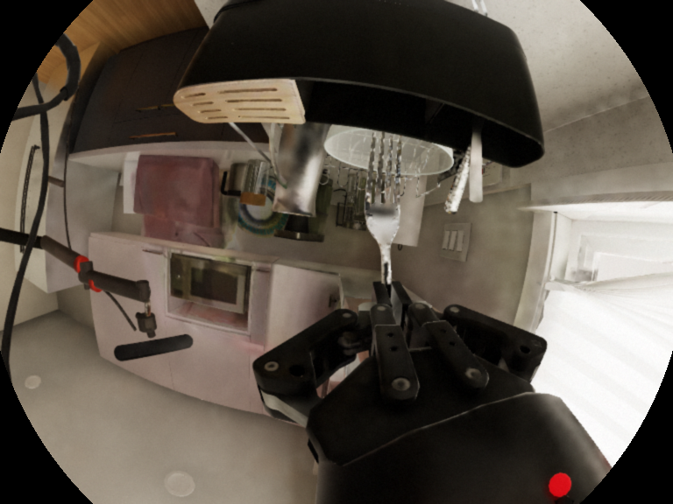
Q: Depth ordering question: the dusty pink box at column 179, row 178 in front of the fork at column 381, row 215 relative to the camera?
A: nope
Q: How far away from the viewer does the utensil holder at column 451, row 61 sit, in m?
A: I'd estimate 0.11 m.
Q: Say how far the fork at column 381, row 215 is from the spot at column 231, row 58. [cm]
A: My estimate is 16 cm.
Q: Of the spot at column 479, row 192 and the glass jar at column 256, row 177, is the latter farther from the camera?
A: yep
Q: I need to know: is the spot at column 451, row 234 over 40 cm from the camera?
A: yep
